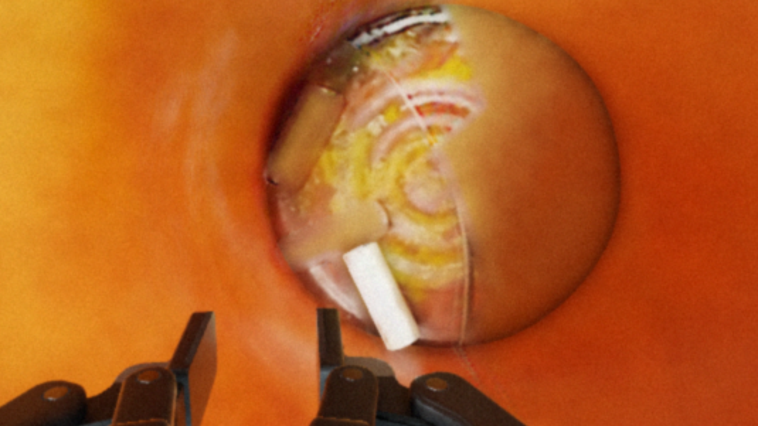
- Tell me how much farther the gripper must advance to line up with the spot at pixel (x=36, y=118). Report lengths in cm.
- 1.4 centimetres
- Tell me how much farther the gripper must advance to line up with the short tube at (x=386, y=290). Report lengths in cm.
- 12.0 centimetres
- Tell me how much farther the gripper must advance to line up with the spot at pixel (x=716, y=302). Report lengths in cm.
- 1.6 centimetres
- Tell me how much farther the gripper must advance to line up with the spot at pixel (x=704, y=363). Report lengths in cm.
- 0.5 centimetres
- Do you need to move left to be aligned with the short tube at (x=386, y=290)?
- No
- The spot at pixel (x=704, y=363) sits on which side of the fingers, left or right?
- Right
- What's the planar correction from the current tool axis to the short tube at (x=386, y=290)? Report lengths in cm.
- 5.9 centimetres to the right and 3.3 centimetres down
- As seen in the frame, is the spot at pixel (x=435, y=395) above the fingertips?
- No
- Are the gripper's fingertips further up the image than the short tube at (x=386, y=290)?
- No
